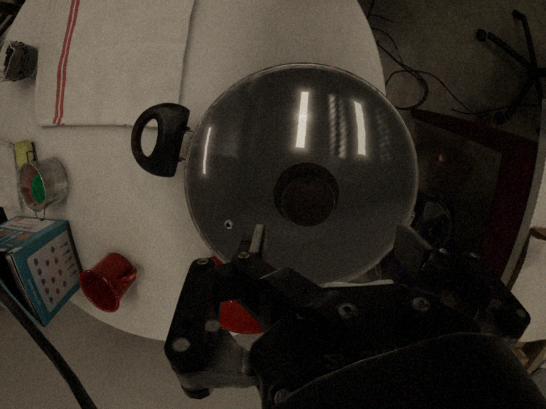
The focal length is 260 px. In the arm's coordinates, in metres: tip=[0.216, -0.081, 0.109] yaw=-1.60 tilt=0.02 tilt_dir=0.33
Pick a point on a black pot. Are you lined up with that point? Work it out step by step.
Black pot: pixel (168, 153)
Spot straight below the gripper: (323, 210)
Error right in the picture: about -0.152 m
Error up in the picture: about 0.042 m
Picture right, in the arm's axes = (cos(yaw), sin(yaw)) = (cos(-1.60), sin(-1.60)) = (-0.029, -1.000)
Picture up, in the arm's axes = (-sin(yaw), cos(yaw)) = (1.000, -0.029)
Move = error right * picture right + error up * picture up = -0.152 * (-0.029, -1.000) + 0.042 * (1.000, -0.029) = (0.046, 0.151) m
Goal = tip + move = (0.216, -0.081) + (0.046, 0.151) = (0.262, 0.070) m
Length of the move = sqrt(0.046^2 + 0.151^2) = 0.158 m
Lined up (within 0.02 m)? 0.158 >= 0.02, so no
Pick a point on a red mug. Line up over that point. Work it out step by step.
Red mug: pixel (111, 273)
Spot straight below the gripper: (323, 210)
Error right in the picture: about -0.322 m
Error up in the picture: about -0.159 m
Picture right, in the arm's axes = (cos(yaw), sin(yaw)) = (cos(-1.60), sin(-1.60)) = (-0.029, -1.000)
Picture up, in the arm's axes = (-sin(yaw), cos(yaw)) = (1.000, -0.029)
Move = error right * picture right + error up * picture up = -0.322 * (-0.029, -1.000) + (-0.159) * (1.000, -0.029) = (-0.150, 0.327) m
Goal = tip + move = (0.216, -0.081) + (-0.150, 0.327) = (0.066, 0.246) m
Length of the move = sqrt((-0.150)^2 + 0.327^2) = 0.360 m
Lined up before the move (within 0.02 m)? 0.360 >= 0.02, so no
